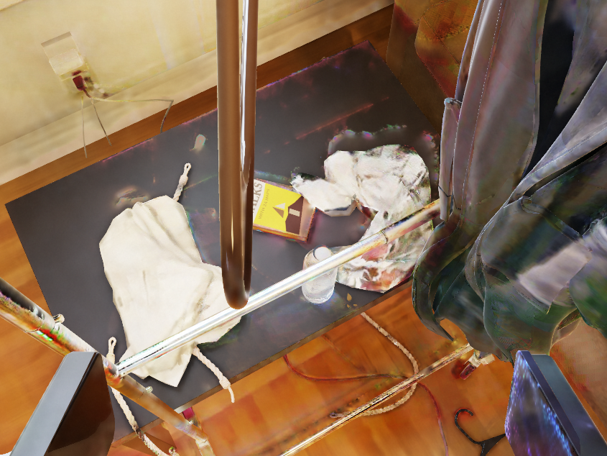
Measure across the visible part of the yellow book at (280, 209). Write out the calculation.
Actual size ~ 11.1 cm
Endpoints: (275, 235), (287, 184)
Size in the image = sqrt((287 - 275)**2 + (235 - 184)**2) = 52 px
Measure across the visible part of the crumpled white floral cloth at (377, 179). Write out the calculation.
Actual size ~ 23.1 cm
Endpoints: (321, 211), (420, 156)
Size in the image = sqrt((420 - 321)**2 + (211 - 156)**2) = 113 px
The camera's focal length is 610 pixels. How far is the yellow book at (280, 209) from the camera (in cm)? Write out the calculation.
Distance = focal length * actual size / size in the image = 610 * 11.1 / 52 = 130.2 cm
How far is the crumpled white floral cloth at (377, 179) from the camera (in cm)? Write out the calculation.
Distance = focal length * actual size / size in the image = 610 * 23.1 / 113 = 124.7 cm
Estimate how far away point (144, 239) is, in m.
1.21
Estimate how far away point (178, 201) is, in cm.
129.0
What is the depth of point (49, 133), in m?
1.74
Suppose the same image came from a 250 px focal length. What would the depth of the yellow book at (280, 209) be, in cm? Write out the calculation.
Distance = focal length * actual size / size in the image = 250 * 11.1 / 52 = 53.4 cm
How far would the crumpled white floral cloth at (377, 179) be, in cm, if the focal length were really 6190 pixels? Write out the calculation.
Distance = focal length * actual size / size in the image = 6190 * 23.1 / 113 = 1265.4 cm
